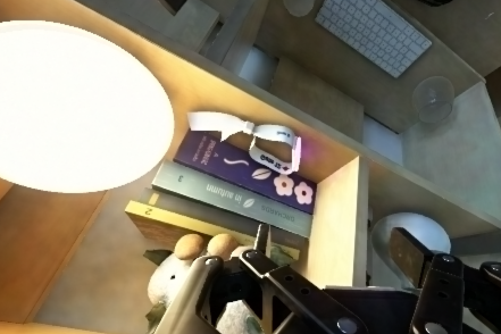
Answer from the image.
Input: The grey book @ (172, 177) sideways from the fingers: how far? [centimetres] Roughly is fine. Answer in a sentence.
Output: Lining my fingers up with the grey book @ (172, 177) takes a sideways move of 16 cm left.
Input: Where's the notebook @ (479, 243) relative to the claw, left or right? Answer in a sentence.
Output: In the photo, the notebook is found to the right of the gripper.
Input: Give me the side offset to the white glowing lamp @ (17, 75), measured from the fingertips. [centimetres] Roughly is fine. Answer in a sentence.
Output: Centering the tool tip on the white glowing lamp @ (17, 75) calls for a sideways translation of 21 cm left.
Input: Where does the purple book @ (209, 153) sit, left or right, with respect to the gripper? Answer in a sentence.
Output: To bring the tool in line with the purple book @ (209, 153), nudge it left.
Input: For point (58, 84), what's the left/right correction for the gripper? [centimetres] Roughly is fine. Answer in a sentence.
Output: The left/right displacement of point (58, 84) relative to the tool tip is 20 cm left.
Input: How far is it, along the gripper's heading, from the fingertips to the notebook? [centimetres] Roughly is fine. Answer in a sentence.
Output: To be level with the notebook, the gripper must still advance 22 cm.
Input: alignment move for point (126, 73)? [centimetres] Roughly is fine. Answer in a sentence.
Output: In the wrist camera view, aligning the jaws with point (126, 73) takes a move of 17 cm left and 12 cm up.
